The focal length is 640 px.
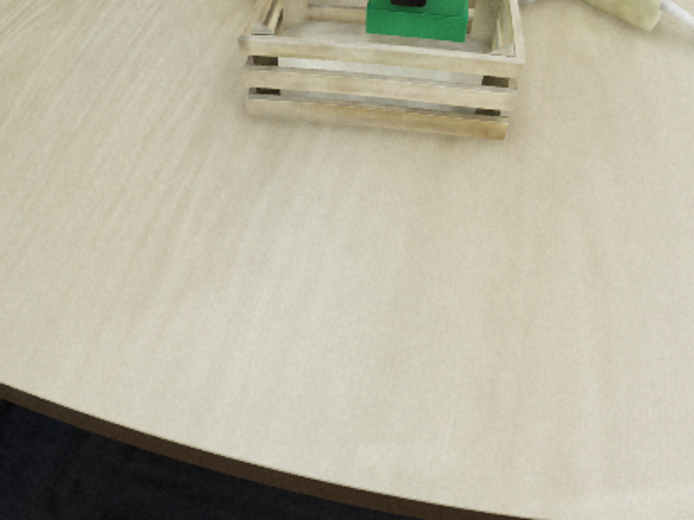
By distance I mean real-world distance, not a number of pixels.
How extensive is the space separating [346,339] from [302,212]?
0.080 meters

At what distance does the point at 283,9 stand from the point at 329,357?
253 mm

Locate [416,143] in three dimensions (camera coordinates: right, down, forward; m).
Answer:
(0.042, -0.069, 0.371)

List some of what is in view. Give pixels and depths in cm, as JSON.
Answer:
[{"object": "green toy brick", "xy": [453, 9], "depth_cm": 35.9}, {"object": "wooden crate", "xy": [307, 83], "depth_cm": 35.6}]

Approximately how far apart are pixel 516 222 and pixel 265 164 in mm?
146

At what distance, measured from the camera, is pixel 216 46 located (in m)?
0.429

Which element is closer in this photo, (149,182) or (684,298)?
(684,298)

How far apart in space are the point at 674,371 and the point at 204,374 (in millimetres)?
228

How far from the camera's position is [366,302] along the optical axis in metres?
0.310

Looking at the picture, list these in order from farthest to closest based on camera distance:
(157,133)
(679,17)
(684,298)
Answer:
(679,17), (157,133), (684,298)

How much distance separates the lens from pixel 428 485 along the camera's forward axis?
25.8 cm

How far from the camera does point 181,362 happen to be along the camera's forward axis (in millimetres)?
291

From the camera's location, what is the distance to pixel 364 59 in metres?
0.336

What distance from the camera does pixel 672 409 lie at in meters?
0.273

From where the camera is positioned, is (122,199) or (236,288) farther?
(122,199)

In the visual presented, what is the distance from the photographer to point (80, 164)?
1.197 feet

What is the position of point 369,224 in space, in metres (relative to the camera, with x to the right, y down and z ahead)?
(0.012, -0.019, 0.337)

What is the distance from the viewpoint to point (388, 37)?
1.395ft
